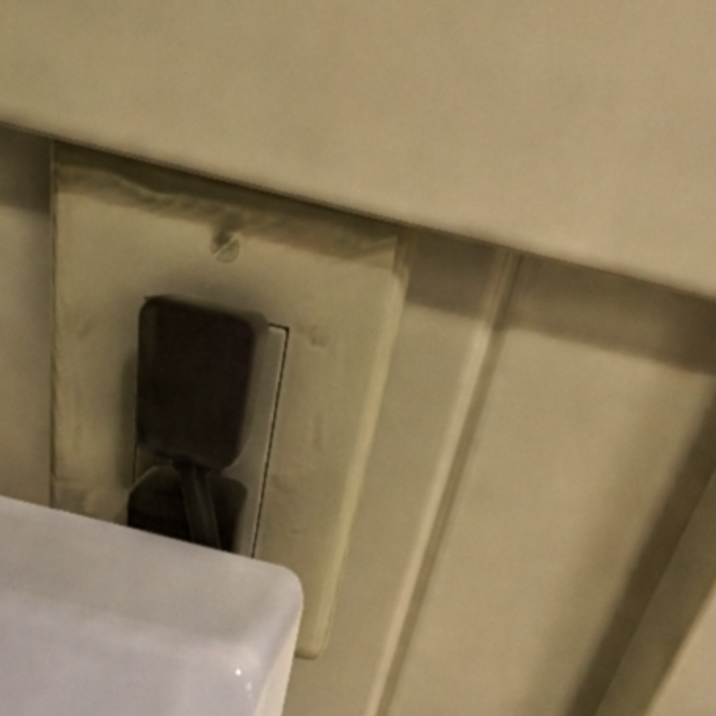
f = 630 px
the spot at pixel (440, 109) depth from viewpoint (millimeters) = 125
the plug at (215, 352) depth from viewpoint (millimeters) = 127
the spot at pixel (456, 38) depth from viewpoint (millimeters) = 122
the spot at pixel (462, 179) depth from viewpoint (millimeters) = 128
